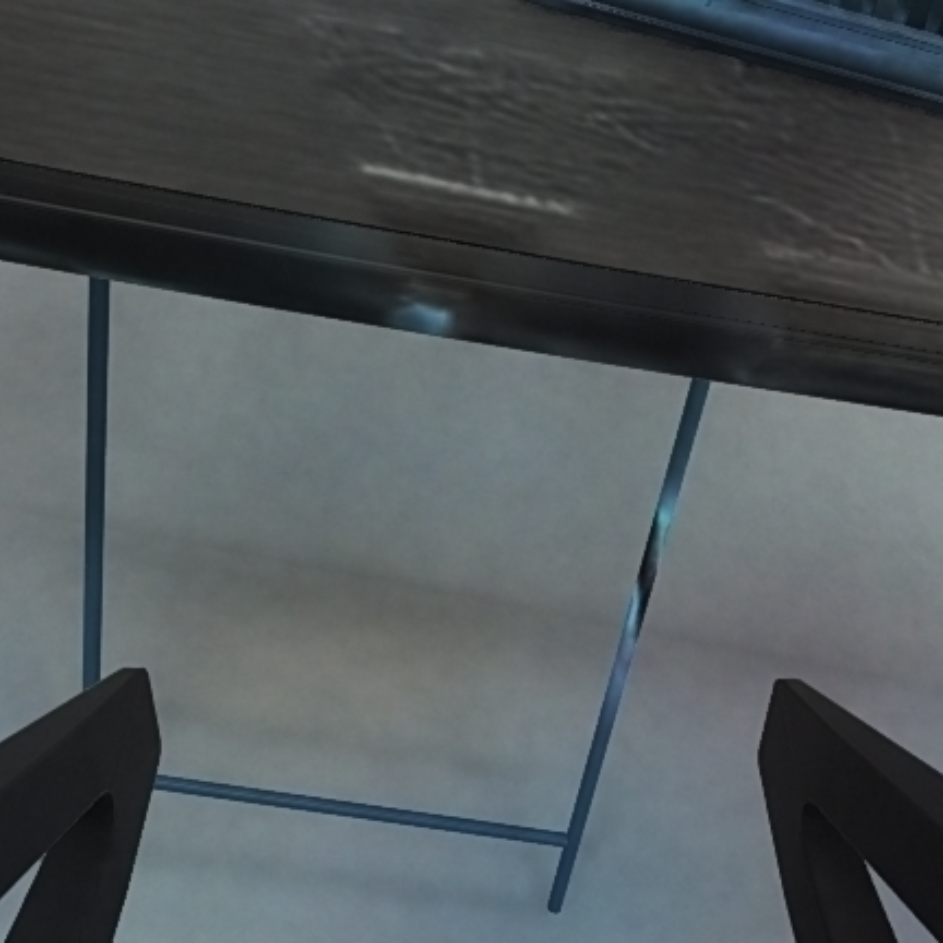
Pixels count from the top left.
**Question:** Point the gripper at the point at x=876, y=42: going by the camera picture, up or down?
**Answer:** up

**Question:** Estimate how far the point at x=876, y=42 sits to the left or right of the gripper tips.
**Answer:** right: 10.7 cm

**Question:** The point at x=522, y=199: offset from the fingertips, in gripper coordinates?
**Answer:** right: 1.3 cm, then up: 3.6 cm, then forward: 13.2 cm

